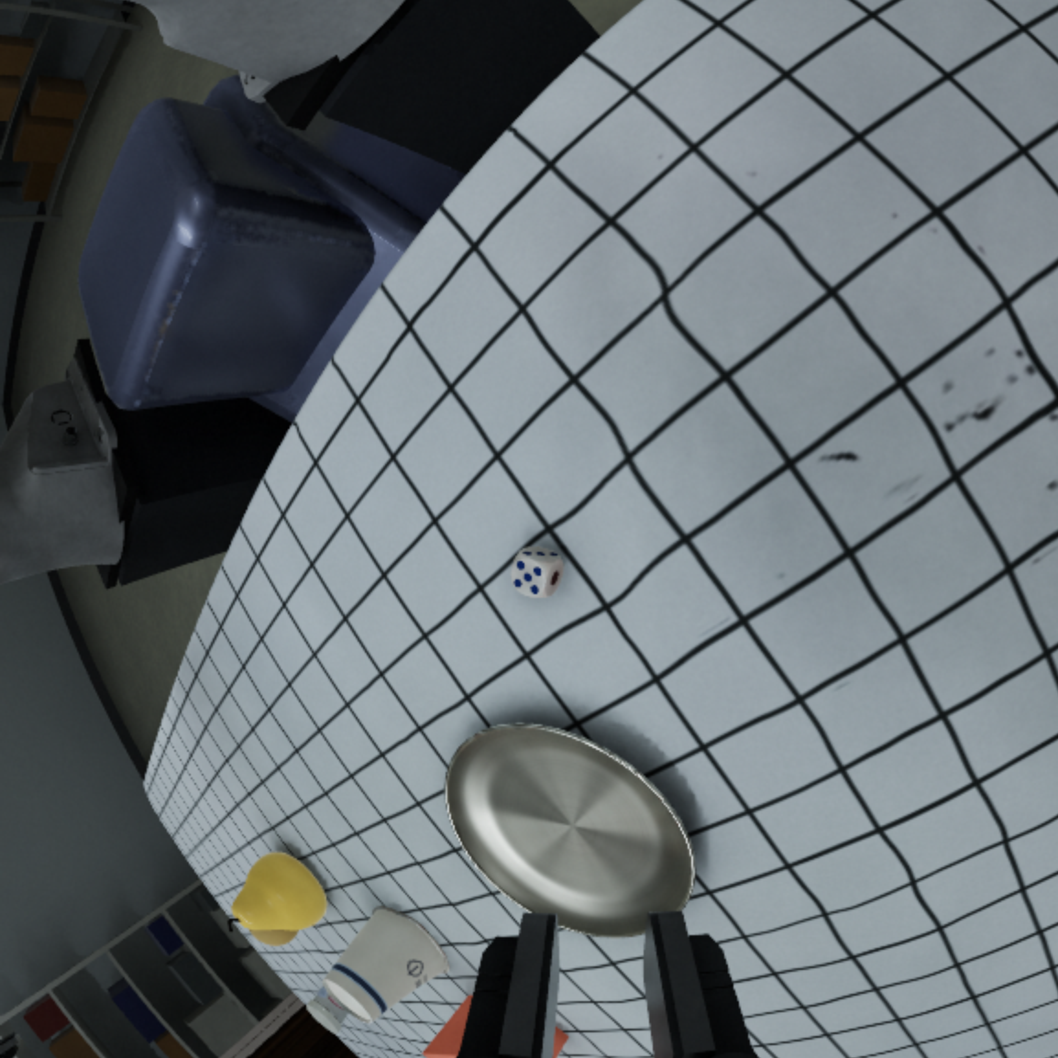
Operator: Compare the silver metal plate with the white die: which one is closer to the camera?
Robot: The white die.
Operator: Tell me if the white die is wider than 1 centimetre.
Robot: Yes.
